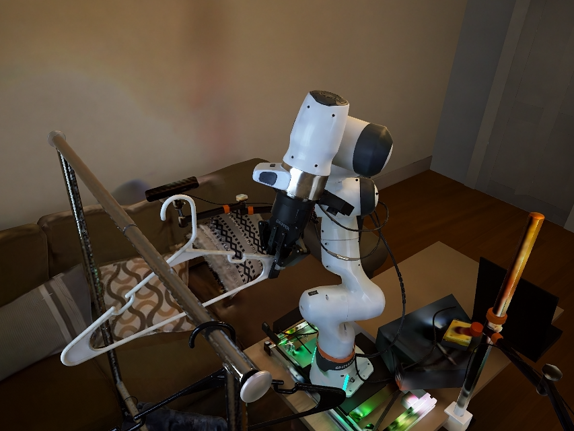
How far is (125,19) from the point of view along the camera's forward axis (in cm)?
218.6

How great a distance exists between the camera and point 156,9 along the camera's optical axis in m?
2.26

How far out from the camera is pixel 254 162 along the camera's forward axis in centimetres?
262.9

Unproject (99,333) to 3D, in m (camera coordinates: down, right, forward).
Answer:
(0.512, -0.815, 1.954)

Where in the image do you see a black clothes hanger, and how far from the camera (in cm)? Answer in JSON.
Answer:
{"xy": [335, 399], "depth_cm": 69.4}

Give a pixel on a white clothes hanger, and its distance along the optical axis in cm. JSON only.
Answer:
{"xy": [82, 345], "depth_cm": 67.3}

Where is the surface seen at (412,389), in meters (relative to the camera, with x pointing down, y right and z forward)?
(0.564, 0.407, 1.493)

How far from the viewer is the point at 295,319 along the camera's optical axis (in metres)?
1.81

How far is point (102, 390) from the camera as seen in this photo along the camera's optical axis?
1794 millimetres

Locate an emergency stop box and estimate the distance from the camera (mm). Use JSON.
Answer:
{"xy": [457, 339], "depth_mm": 1505}

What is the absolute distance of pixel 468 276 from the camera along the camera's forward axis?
2113 millimetres

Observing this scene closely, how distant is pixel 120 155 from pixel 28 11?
2.635 ft

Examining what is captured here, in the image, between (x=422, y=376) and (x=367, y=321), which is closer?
(x=422, y=376)

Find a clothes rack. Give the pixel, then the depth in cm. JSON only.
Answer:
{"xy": [150, 254], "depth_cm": 63.7}

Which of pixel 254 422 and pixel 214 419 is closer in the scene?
pixel 214 419

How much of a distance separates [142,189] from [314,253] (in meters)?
1.08

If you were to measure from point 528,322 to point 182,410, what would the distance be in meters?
1.38

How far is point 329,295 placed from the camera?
1.30 meters

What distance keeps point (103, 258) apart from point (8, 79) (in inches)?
35.35

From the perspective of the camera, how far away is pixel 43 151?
220.3 centimetres

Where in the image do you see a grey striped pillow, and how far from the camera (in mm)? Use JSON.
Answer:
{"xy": [16, 337], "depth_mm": 1830}
